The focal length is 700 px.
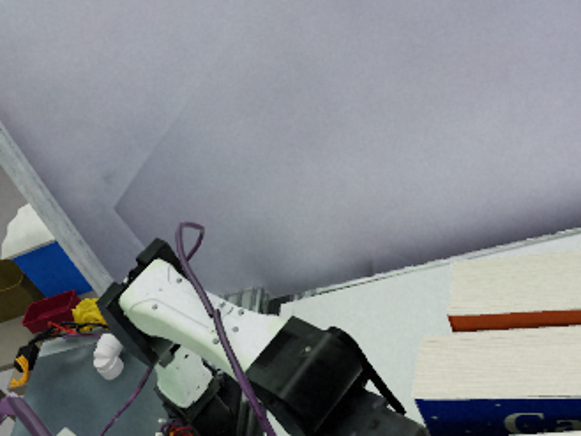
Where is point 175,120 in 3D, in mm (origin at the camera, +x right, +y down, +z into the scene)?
(-174, -150, 1049)

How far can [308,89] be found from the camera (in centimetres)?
99.3

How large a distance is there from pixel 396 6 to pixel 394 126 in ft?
0.64

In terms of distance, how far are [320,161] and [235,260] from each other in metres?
0.27

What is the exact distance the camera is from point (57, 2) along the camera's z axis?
0.93m

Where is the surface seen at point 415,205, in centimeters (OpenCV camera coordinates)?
(20.2, -2.2, 111.3)

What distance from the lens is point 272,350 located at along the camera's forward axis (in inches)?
21.54

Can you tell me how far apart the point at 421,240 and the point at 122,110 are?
1.746 ft

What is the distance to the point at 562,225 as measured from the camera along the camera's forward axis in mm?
1106

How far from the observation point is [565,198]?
107.0 centimetres

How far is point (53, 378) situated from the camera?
4.321 feet

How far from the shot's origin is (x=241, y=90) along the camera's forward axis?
100.5 centimetres

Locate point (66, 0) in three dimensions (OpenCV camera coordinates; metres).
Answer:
(-0.317, -0.314, 0.928)

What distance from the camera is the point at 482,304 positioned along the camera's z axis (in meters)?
0.21

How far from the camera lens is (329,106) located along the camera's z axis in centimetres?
100.9
